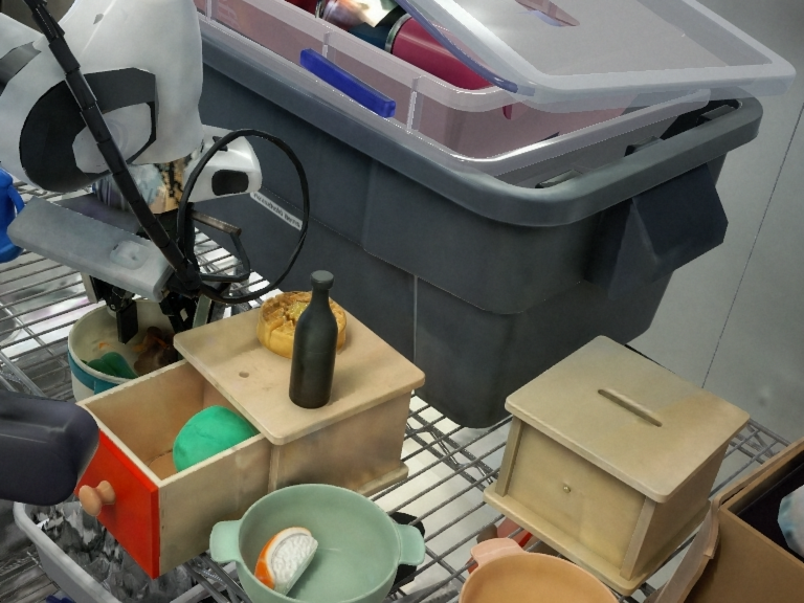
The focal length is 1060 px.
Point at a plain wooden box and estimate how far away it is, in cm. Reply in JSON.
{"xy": [584, 477], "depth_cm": 83.6}
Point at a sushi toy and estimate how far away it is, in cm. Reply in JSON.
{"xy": [276, 570], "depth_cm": 76.8}
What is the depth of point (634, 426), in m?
0.839
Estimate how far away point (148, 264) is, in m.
0.777
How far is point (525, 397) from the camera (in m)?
0.852
